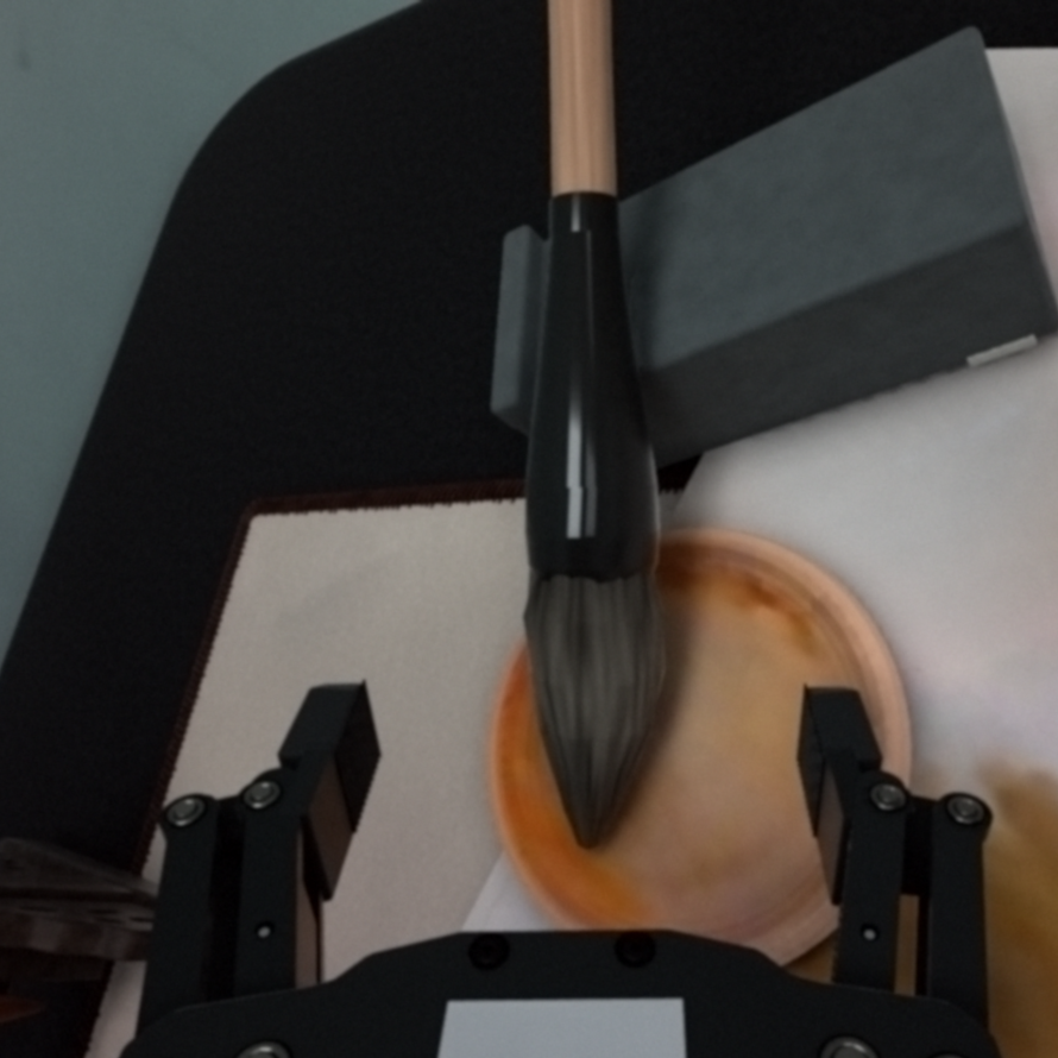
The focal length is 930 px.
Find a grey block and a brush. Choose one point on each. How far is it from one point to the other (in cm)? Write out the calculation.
Grey block: at (732, 247), depth ≈ 20.6 cm
Brush: at (577, 584), depth ≈ 19.3 cm
Difference in the image plane ≈ 8.1 cm
Depth difference = 20.6 - 19.3 = 1.3 cm
Total distance = sqrt(difference in the image plane^2 + depth difference^2) = sqrt(8.1^2 + 1.3^2) = 8.2 cm
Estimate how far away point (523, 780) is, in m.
0.233
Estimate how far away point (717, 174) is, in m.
0.218
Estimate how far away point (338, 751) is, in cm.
13.8
